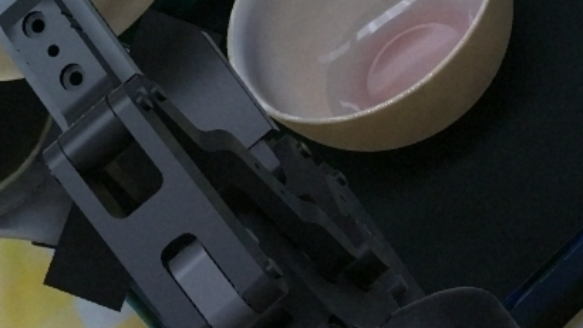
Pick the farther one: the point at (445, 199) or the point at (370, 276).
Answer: the point at (445, 199)
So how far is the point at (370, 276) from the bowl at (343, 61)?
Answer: ~19.6 inches
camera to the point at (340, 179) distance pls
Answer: ~30.6 inches
